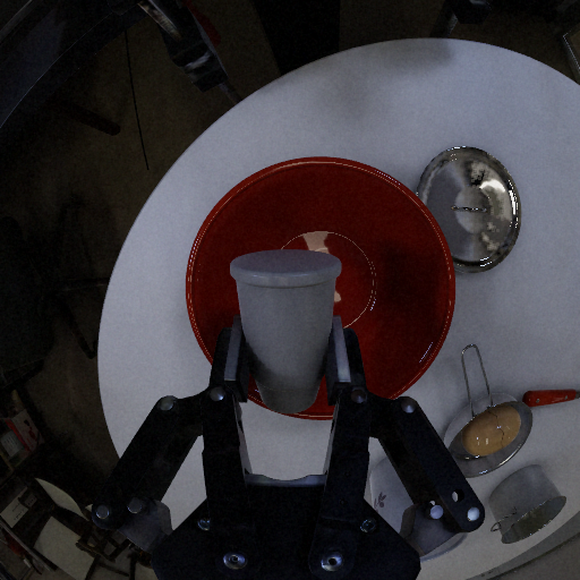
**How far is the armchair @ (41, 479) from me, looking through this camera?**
99.0 centimetres

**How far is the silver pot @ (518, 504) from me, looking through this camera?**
19.9 centimetres

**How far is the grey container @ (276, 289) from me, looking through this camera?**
10.2 centimetres

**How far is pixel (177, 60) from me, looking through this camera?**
12.1 centimetres

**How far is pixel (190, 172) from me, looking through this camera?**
21.0 centimetres

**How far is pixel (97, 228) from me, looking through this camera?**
101.8 centimetres

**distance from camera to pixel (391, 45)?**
16.6 centimetres

